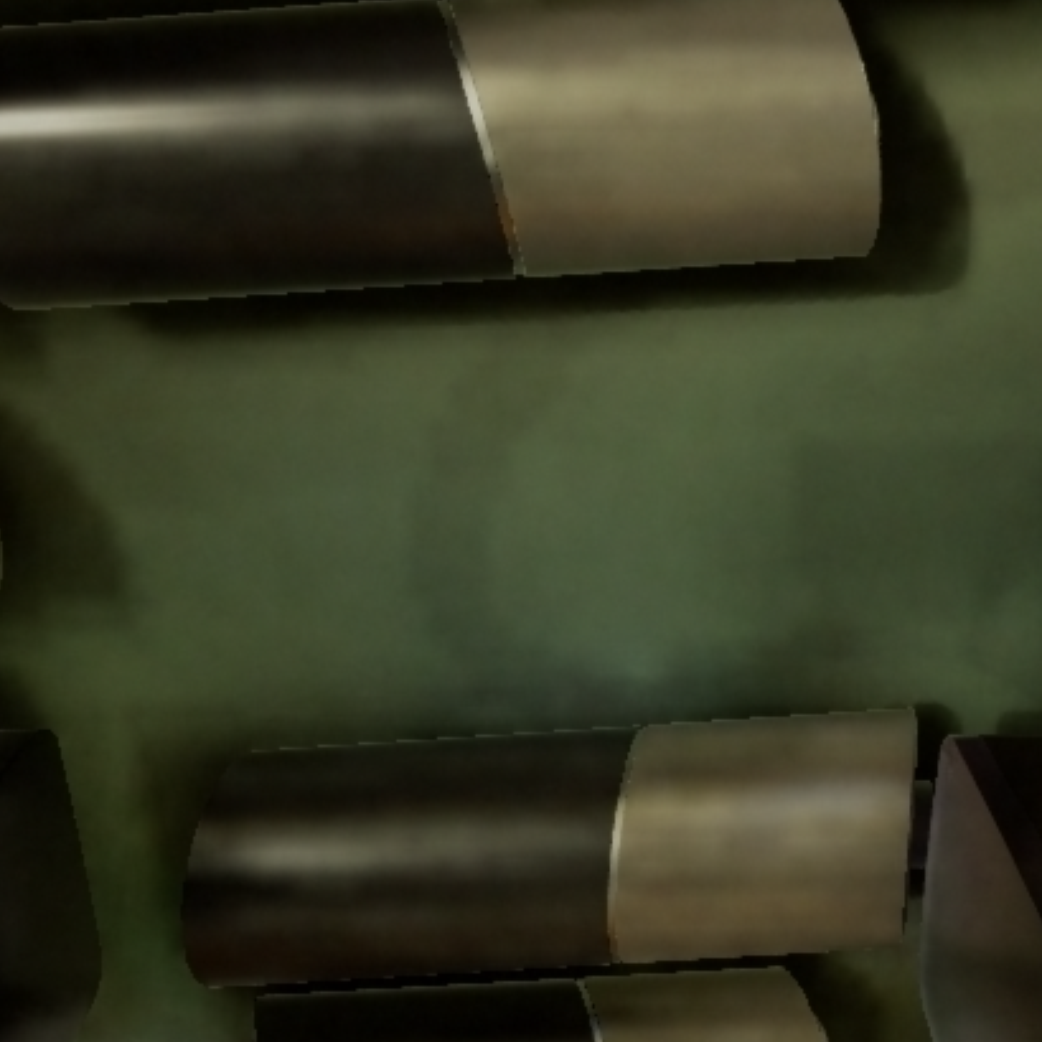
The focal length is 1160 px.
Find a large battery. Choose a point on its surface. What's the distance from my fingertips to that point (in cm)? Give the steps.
Where the fingertips would meet: at (516, 823), depth ≈ 8.1 cm
Large battery: at (293, 903), depth ≈ 7.4 cm
Ahead = object depth − fingertip depth = 7.4 − 8.1 = -0.7 cm
Right of the fingertips ≈ -1.4 cm
Down from the fingertips ≈ 0.3 cm
Total distance = √(ahead² + right² + down²) = √((-0.7)² + (-1.4)² + 0.3²) = 1.6 cm
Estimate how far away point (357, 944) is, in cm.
7.4
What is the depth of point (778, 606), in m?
0.082
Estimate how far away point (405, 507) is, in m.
0.079
